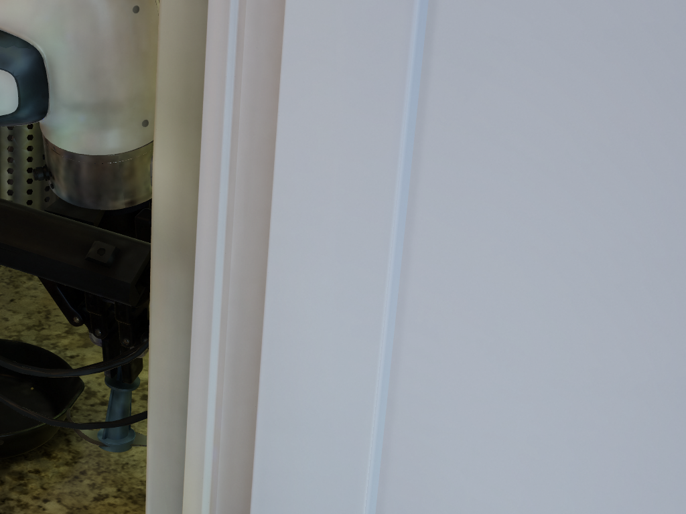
- Please determine whether the point at column 104, row 320 is closer to the camera than the point at column 0, row 345. Yes or no?
- Yes.
- Guess how far the point at column 31, row 426 is from the lens. Report lengths in meters. Tell me briefly.
- I'd estimate 1.67 m.
- Does the gap between the lens and the point at column 118, row 350 exceed 3.6 m? Yes or no?
- No.
- i need the depth for the point at column 114, row 177
Report lengths in meters. Tell me briefly.
- It's roughly 1.36 m from the lens.
